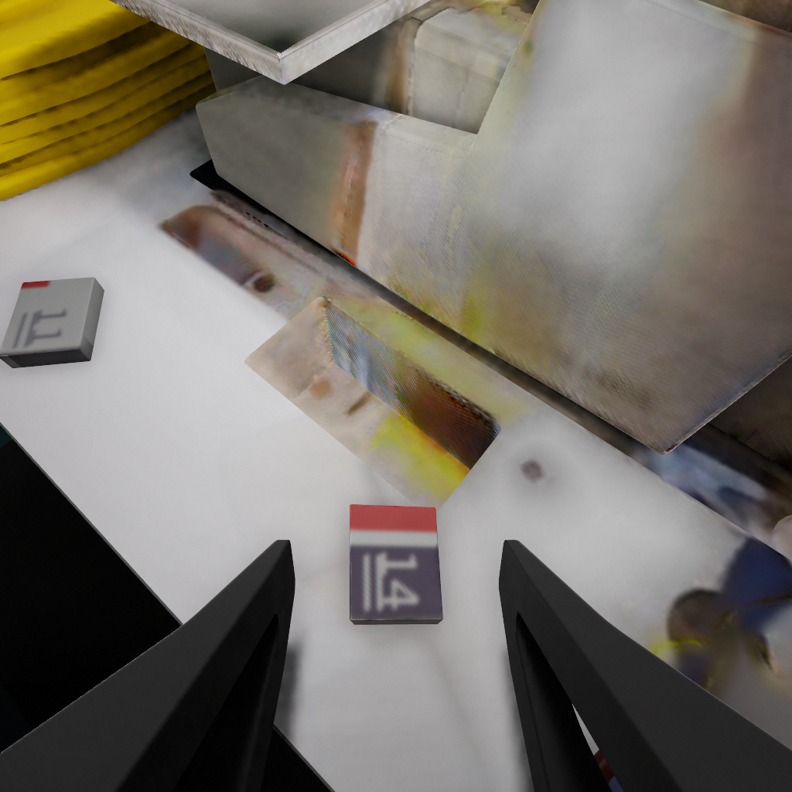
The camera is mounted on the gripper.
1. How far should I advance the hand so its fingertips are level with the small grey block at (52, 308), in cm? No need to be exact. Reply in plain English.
To be level with the small grey block at (52, 308), the gripper must still advance 8cm.
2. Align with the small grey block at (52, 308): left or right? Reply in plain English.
To center on the small grey block at (52, 308), the arm must translate left.
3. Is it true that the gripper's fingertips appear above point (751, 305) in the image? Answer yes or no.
No.
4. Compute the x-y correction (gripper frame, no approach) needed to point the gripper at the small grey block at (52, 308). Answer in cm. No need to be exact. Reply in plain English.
Aligning the claw with the small grey block at (52, 308) in gripper coordinates takes 12cm to the left and 3cm up.
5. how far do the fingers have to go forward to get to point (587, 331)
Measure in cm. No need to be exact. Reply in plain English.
For the fingertips to be even with point (587, 331), the arm must advance 4cm.
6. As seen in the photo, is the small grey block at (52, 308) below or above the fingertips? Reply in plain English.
In the photo, the small grey block at (52, 308) is above the fingertips.
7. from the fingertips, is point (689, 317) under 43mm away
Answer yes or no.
no
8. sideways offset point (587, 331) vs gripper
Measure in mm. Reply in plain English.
The sideways correction needed to align the end effector with point (587, 331) is 51mm to the right.
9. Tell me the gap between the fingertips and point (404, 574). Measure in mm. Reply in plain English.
Straight-line range from the fingertips to point (404, 574): 15mm.
